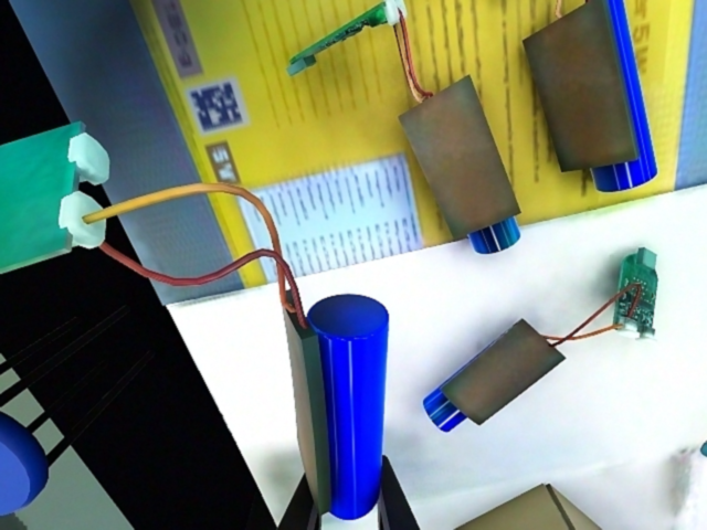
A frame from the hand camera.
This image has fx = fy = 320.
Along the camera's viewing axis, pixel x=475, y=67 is 12.7 cm out.
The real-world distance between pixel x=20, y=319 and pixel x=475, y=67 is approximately 143.6 cm.
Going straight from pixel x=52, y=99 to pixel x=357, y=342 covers 112.6 cm.
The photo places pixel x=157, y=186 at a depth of 14.3 cm.
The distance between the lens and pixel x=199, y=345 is 16.9 cm.
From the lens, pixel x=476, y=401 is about 15.5 cm away.
